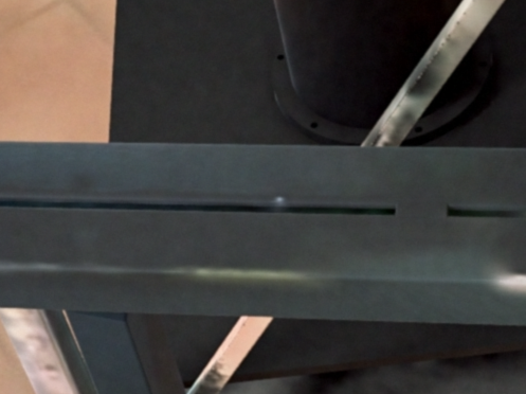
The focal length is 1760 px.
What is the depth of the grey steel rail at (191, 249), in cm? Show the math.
Real size: about 6.8 cm
Edge pixels: (190, 314), (194, 144)
Size in pixels = sqrt((194 - 190)^2 + (314 - 144)^2) = 170 px
Distance from the camera = focal length * real size / size in pixels = 1760 * 6.8 / 170 = 70.4 cm
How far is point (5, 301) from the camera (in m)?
0.696
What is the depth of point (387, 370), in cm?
144.1
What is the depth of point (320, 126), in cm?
148.6
